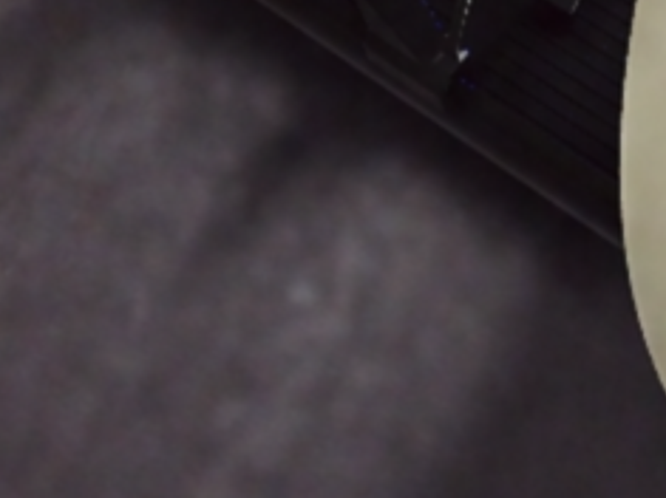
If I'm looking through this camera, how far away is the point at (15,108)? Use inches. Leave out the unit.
15.1

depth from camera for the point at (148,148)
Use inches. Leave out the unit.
14.7

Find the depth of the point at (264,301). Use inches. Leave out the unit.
14.1

